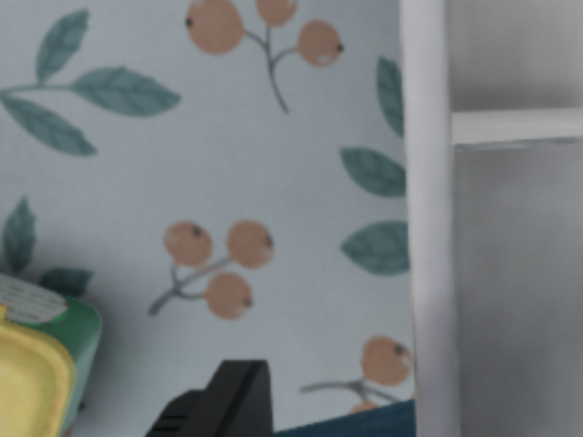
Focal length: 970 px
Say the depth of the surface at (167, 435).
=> The camera sees the surface at (167, 435) at a depth of 13.7 cm.
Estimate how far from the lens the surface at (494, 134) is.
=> The z-distance from the camera to the surface at (494, 134) is 14.4 cm.
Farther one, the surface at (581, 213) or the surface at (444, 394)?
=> Ranking the surface at (581, 213) and the surface at (444, 394) by depth, the farther comes out as the surface at (581, 213).
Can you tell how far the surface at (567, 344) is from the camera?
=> From the viewpoint of this photo, the surface at (567, 344) is 19.1 cm away.
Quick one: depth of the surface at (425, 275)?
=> The distance from the camera to the surface at (425, 275) is 13.4 cm.
